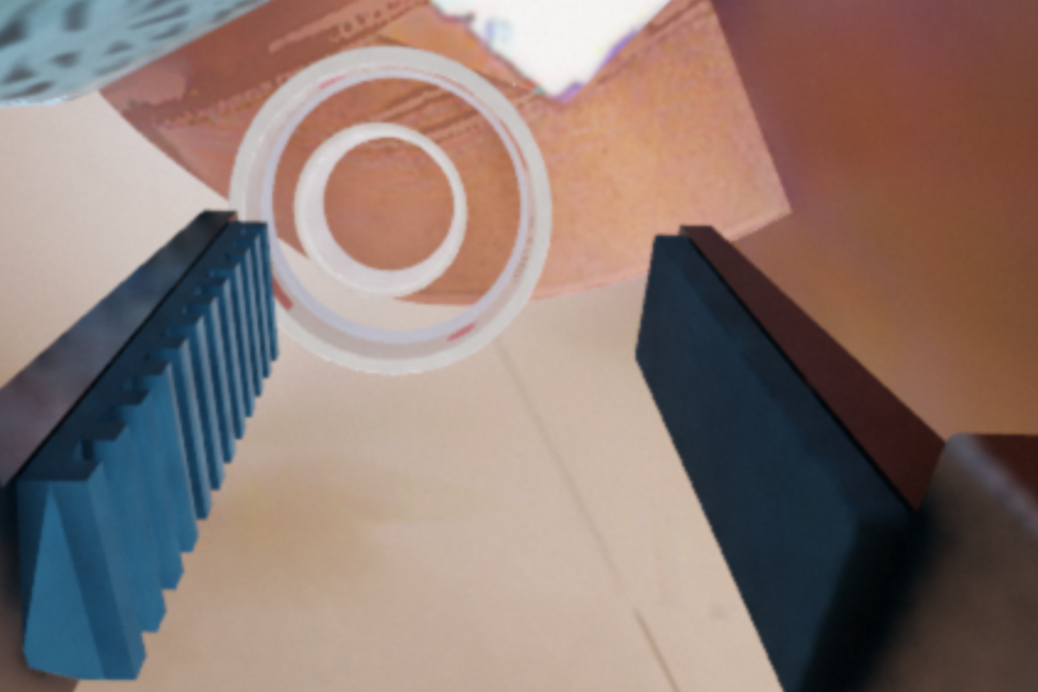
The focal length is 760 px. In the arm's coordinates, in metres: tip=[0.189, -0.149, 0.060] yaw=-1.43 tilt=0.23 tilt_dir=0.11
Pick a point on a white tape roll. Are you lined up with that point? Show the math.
White tape roll: pixel (371, 57)
Going straight down, the gripper lands at: (448, 207)
Offset right in the image ~ -0.020 m
Offset up in the image ~ 0.038 m
Image right, in the arm's axes = (cos(yaw), sin(yaw)) = (cos(-1.43), sin(-1.43)) = (0.140, -0.990)
Image up, in the arm's axes = (-sin(yaw), cos(yaw)) = (0.990, 0.140)
Move = offset right * image right + offset up * image up = -0.020 * (0.140, -0.990) + 0.038 * (0.990, 0.140) = (0.035, 0.025) m
New position = tip + move = (0.189, -0.149) + (0.035, 0.025) = (0.224, -0.124) m
Length of the move = sqrt(0.035**2 + 0.025**2) = 0.043 m
Lined up (within 0.02 m)? 0.043 >= 0.02, so no
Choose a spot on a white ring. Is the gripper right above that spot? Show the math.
White ring: pixel (396, 285)
Going straight down, the gripper lands at: (448, 207)
Offset right in the image ~ -0.014 m
Offset up in the image ~ -0.019 m
Image right, in the arm's axes = (cos(yaw), sin(yaw)) = (cos(-1.43), sin(-1.43)) = (0.140, -0.990)
Image up, in the arm's axes = (-sin(yaw), cos(yaw)) = (0.990, 0.140)
Move = offset right * image right + offset up * image up = -0.014 * (0.140, -0.990) + (-0.019) * (0.990, 0.140) = (-0.021, 0.011) m
New position = tip + move = (0.189, -0.149) + (-0.021, 0.011) = (0.168, -0.138) m
Length of the move = sqrt((-0.021)**2 + 0.011**2) = 0.024 m
Lined up (within 0.02 m)? 0.024 >= 0.02, so no
